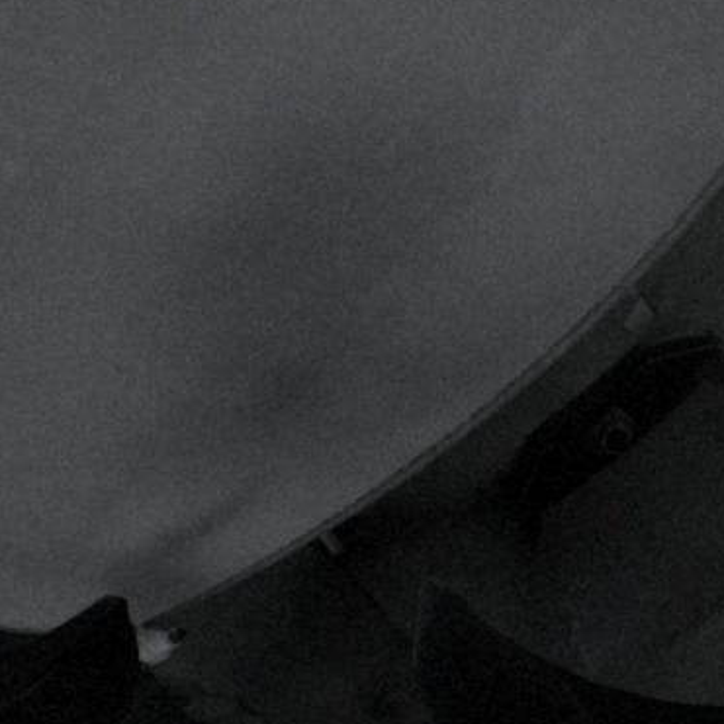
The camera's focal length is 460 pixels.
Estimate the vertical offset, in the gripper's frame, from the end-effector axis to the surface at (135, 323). 6.7 cm up.
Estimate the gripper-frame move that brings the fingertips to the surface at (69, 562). 16.9 cm left, 11.9 cm down and 20.8 cm forward.
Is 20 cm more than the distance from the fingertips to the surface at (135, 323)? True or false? True.
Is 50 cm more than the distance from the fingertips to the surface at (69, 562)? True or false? True.
